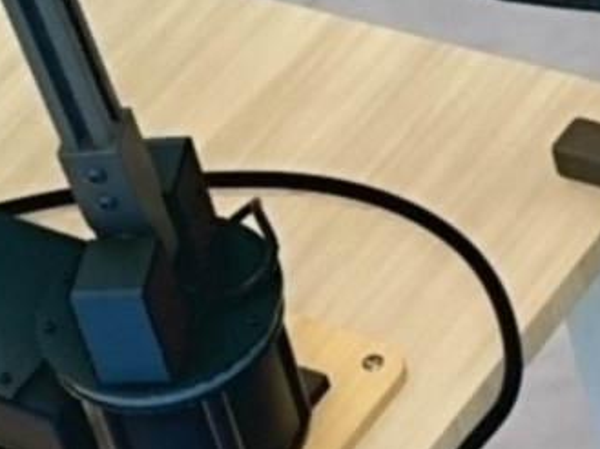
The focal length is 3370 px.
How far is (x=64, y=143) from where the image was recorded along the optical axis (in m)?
1.269

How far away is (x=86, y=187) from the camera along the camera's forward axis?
1.280m

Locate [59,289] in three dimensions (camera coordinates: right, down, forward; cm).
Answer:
(-9.6, 2.6, 135.4)

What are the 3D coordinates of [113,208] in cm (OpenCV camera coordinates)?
(-7.1, -0.6, 128.4)

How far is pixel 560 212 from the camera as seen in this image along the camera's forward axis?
1.451 metres

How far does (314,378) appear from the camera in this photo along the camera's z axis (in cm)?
138.8

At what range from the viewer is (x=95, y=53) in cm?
125.6

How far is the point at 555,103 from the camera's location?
1506mm

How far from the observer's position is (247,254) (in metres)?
1.344

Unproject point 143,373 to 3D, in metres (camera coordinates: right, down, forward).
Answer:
(-0.060, 0.057, 1.300)

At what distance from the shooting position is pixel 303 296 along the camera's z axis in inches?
57.09

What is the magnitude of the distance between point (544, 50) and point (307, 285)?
1.228 metres

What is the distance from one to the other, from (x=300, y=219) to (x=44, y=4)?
0.292 m

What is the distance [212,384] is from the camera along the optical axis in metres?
1.308
